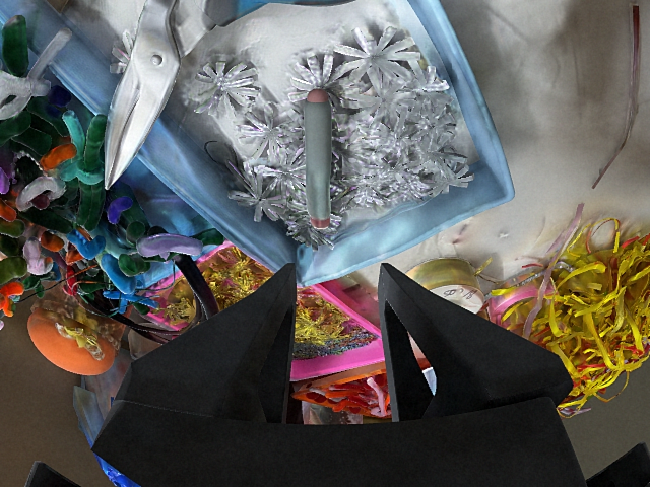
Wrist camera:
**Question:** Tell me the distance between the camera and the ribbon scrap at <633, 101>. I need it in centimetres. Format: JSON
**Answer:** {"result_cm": 11.4}

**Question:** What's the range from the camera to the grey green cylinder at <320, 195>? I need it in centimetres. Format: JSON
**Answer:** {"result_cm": 14.6}

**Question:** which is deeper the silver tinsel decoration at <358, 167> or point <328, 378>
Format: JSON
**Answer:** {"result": "point <328, 378>"}

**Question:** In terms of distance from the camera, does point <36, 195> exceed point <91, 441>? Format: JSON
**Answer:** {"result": false}

